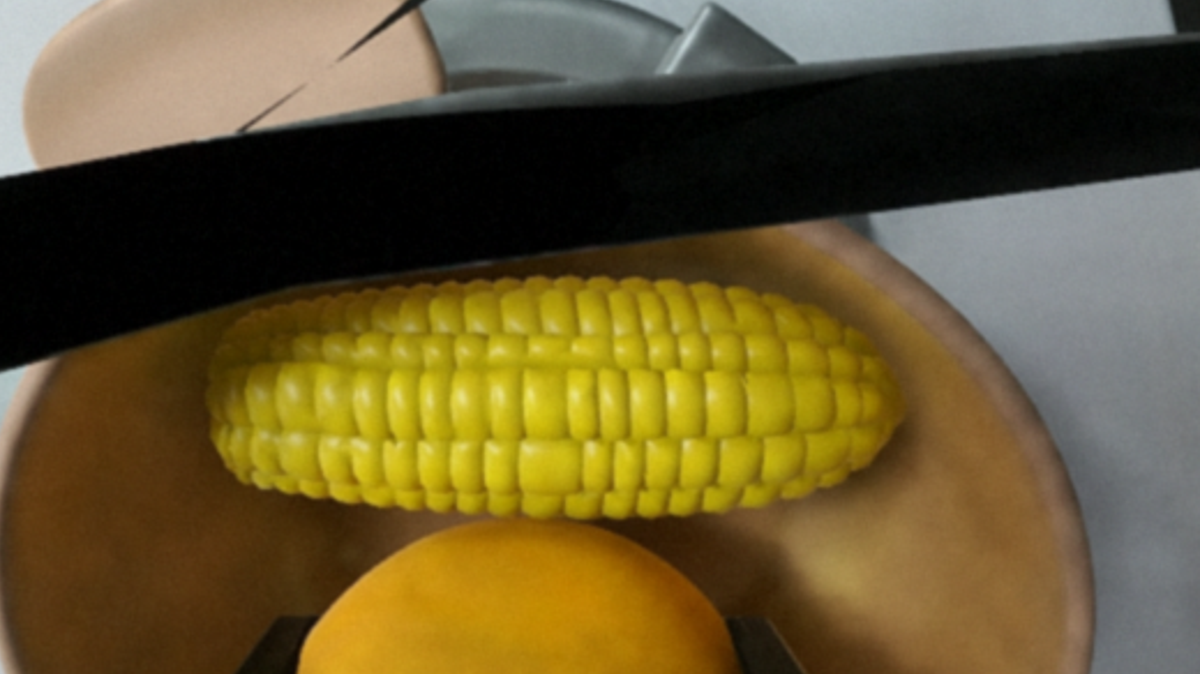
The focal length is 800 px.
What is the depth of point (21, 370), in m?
0.17
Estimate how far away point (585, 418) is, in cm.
9.2
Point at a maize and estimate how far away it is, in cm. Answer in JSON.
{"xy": [458, 393], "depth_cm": 9.3}
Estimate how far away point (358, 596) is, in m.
0.09
